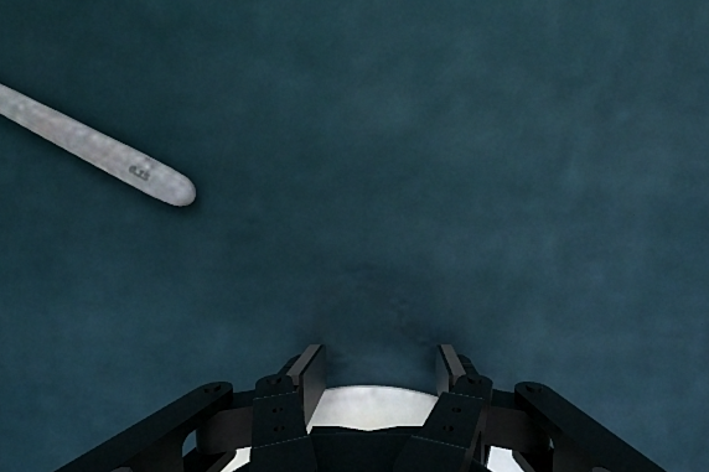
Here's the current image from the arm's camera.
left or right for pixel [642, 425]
I'd say right.
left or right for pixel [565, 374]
I'd say right.
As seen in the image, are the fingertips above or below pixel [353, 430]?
The fingertips appear above pixel [353, 430] in the image.
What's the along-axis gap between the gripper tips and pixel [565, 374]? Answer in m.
Pixel [565, 374] is 0.009 m ahead.
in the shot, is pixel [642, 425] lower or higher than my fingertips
In the shot, pixel [642, 425] appears lower than the fingertips.
